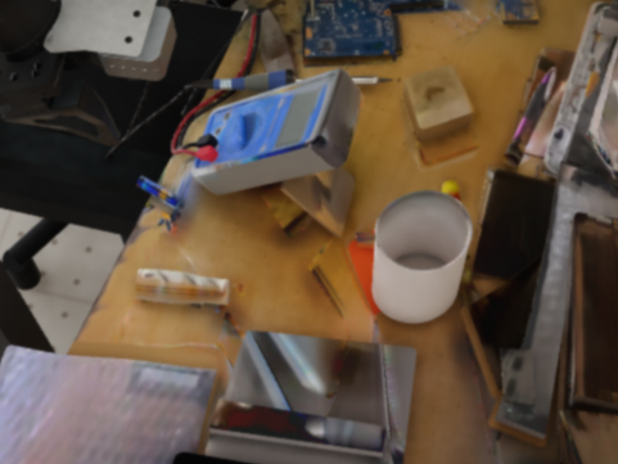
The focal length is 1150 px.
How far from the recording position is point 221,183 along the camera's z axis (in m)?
1.076

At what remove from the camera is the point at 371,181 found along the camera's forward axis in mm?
1117

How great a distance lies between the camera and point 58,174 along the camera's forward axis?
1.302 meters

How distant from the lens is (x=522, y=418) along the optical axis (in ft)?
3.209

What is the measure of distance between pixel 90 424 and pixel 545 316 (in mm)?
410

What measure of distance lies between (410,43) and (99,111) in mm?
496

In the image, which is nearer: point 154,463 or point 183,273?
point 154,463

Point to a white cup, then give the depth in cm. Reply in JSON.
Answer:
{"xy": [416, 240], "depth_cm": 105.3}

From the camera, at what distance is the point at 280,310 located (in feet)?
3.456

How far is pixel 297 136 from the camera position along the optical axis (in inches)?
39.28

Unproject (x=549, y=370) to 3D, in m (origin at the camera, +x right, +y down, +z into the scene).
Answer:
(0.206, 0.120, 0.997)

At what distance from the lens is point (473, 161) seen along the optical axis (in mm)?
1126

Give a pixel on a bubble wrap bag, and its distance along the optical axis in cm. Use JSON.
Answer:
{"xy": [136, 406], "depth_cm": 99.9}

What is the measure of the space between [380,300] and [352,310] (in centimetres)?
3.5

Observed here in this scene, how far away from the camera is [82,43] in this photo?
724 millimetres

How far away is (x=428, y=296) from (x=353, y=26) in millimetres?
337

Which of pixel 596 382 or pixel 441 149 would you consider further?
pixel 441 149

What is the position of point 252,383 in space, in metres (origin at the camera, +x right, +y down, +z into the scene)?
(-0.049, 0.132, 0.996)
